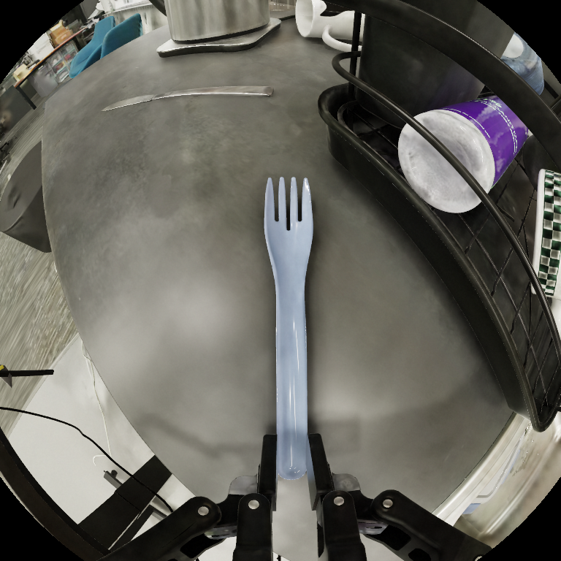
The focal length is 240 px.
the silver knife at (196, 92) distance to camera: 17.4cm
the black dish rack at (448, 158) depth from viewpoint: 6.4cm
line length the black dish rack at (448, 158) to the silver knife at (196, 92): 23.4cm
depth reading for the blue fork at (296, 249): 12.9cm
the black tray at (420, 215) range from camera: 10.3cm
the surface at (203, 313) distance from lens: 13.1cm
